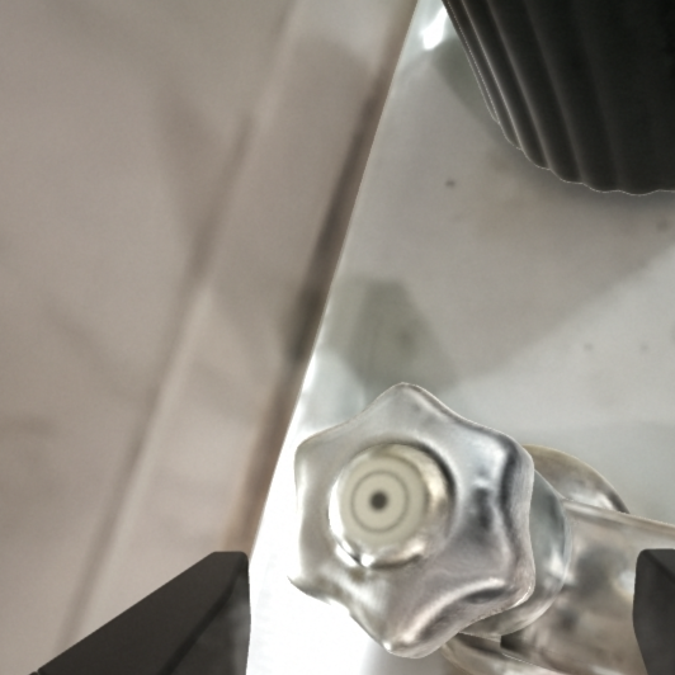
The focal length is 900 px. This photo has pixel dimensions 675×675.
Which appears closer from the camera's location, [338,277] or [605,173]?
[605,173]

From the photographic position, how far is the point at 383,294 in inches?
8.10

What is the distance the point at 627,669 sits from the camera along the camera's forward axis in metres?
0.132

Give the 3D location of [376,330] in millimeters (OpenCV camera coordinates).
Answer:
(9, -2, 203)

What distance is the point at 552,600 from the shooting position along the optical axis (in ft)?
0.459

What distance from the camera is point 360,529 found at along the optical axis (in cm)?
11.2

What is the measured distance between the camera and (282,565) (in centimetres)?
19.3

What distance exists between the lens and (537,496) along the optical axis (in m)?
0.138

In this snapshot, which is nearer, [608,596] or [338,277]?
[608,596]

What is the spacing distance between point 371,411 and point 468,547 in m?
0.023

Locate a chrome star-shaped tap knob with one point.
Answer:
(439,552)

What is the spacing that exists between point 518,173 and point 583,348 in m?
0.045

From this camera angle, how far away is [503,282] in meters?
0.195

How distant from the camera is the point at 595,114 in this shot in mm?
163

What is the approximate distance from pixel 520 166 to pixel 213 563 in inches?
5.29

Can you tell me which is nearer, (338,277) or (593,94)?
(593,94)

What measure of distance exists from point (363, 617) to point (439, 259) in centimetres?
10.7

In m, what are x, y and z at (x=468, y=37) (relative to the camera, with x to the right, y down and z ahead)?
(0.024, -0.056, 0.167)
